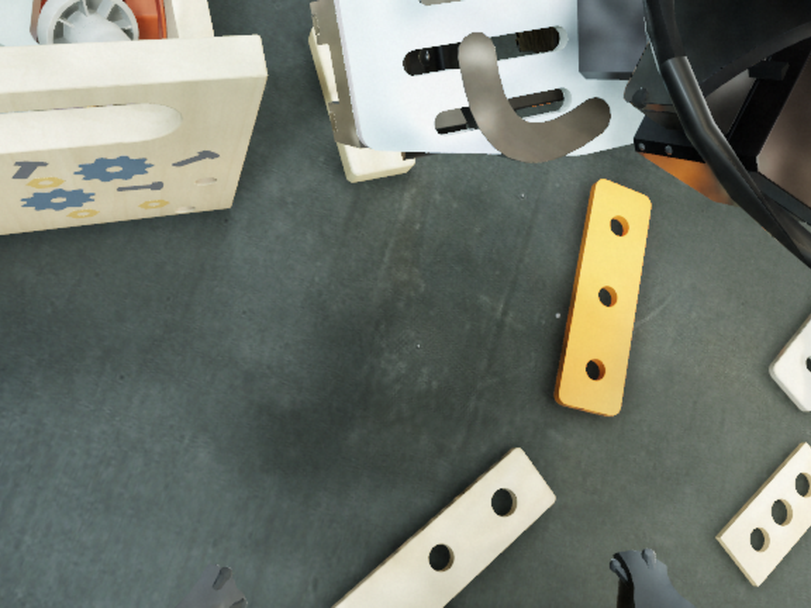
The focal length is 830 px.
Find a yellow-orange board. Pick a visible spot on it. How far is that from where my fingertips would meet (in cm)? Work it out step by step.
Where the fingertips would meet: pixel (428, 571), depth ≈ 11.3 cm
Yellow-orange board: pixel (614, 324), depth ≈ 38.3 cm
Forward = object depth − fingertip depth = 38.3 − 11.3 = 27.0 cm
Right of the fingertips ≈ 8.6 cm
Down from the fingertips ≈ -2.7 cm
Distance = √(forward² + right² + down²) = √(27.0² + 8.6² + (-2.7)²) = 28.5 cm
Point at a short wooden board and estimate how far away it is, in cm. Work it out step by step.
Location: (739, 548)
Edges: (756, 492), (802, 534)
Size in pixels = √((802 − 756)² + (534 − 492)²) = 62 px
Physical size ≈ 3.1 cm
Distance from the camera = focal length × physical size / size in pixels = 830 × 3.1 / 62 = 41.5 cm
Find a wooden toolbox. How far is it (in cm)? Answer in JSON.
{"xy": [89, 155], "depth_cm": 25.3}
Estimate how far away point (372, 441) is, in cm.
34.3
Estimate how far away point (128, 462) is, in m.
0.312
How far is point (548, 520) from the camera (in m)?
0.361
